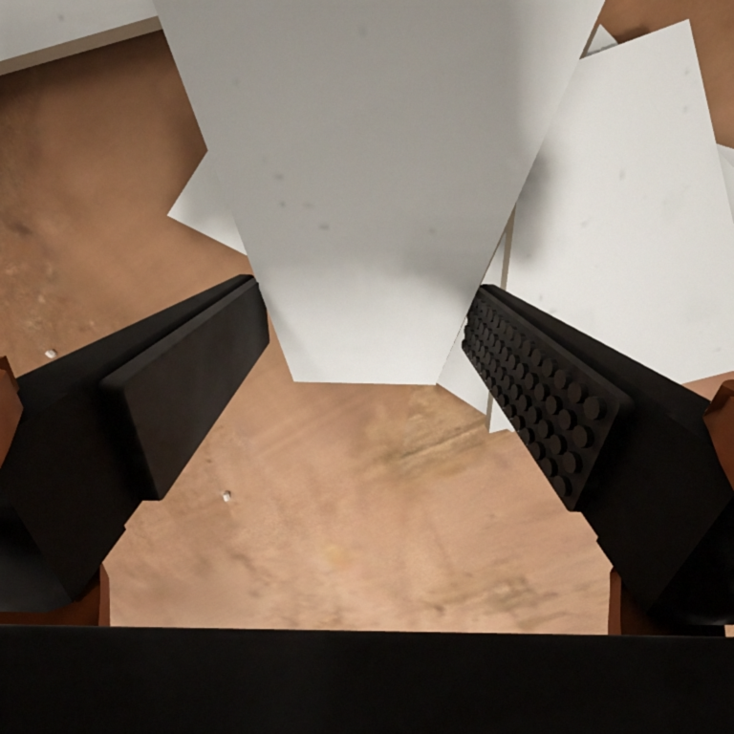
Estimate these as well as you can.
- distance from camera to the spot at (188, 24) (inches): 2.7
- depth order the spot at (709, 269) vs the spot at (456, 76) - farther: spot at (709, 269)
- nearer to lens (the spot at (460, 48) / the spot at (559, 666)): spot at (559, 666)
- d(the spot at (559, 666), the spot at (709, 269)) (inches): 6.4
- estimated depth of the spot at (494, 664) (inches): 0.6
